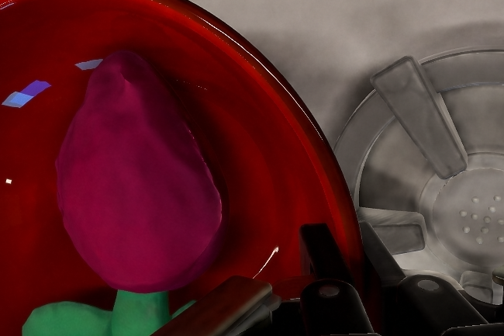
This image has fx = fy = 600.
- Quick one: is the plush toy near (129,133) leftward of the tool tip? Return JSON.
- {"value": true}
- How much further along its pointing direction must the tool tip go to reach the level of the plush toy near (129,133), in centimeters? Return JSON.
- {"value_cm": 2}
